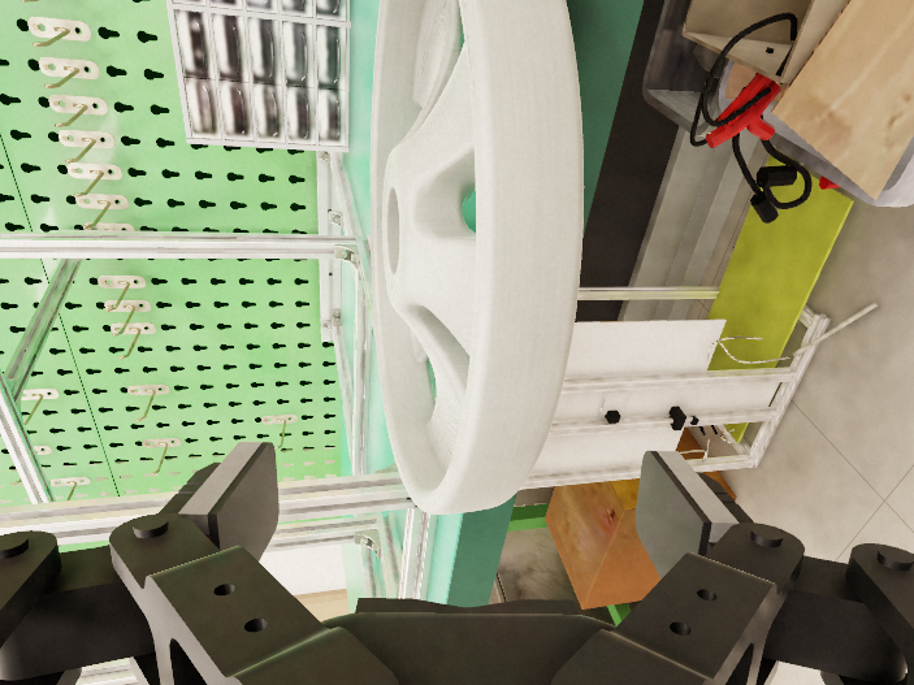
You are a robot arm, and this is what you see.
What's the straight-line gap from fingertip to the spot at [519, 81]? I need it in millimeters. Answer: Around 124 millimeters
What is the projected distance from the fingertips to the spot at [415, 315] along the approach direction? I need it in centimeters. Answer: Around 18.4 centimeters
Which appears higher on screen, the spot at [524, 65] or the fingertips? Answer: The spot at [524, 65]
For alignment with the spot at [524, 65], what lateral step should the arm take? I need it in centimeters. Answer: Right by 2.1 centimeters
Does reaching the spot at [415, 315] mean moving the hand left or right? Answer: Left
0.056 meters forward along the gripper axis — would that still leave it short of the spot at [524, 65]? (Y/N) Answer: Y
